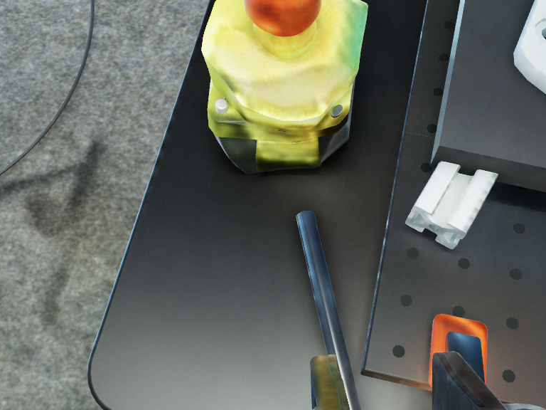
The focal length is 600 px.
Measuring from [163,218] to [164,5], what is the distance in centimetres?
117.6

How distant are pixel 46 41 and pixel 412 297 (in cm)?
128.1

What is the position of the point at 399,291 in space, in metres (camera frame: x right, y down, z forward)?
(0.063, 0.043, 0.296)

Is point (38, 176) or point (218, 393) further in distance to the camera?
point (38, 176)

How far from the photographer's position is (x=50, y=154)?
123.5cm

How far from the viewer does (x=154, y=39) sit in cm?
135.1

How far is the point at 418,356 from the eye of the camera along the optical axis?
11.13 inches

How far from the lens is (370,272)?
0.314m

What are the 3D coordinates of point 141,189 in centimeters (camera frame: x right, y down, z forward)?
(-26.1, -3.0, 119.4)

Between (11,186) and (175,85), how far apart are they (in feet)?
1.294

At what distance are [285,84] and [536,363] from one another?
17.7 cm

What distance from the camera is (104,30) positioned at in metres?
1.366

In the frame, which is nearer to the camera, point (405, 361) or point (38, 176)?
point (405, 361)

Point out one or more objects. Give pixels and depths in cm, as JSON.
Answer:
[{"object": "writing utensil", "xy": [313, 240], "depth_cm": 31.1}, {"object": "stop button", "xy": [264, 65], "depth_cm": 28.9}]

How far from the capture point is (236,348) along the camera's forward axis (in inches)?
11.81

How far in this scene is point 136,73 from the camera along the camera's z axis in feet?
4.308

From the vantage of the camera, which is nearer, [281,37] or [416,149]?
[281,37]

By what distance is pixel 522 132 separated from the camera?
28.2 cm
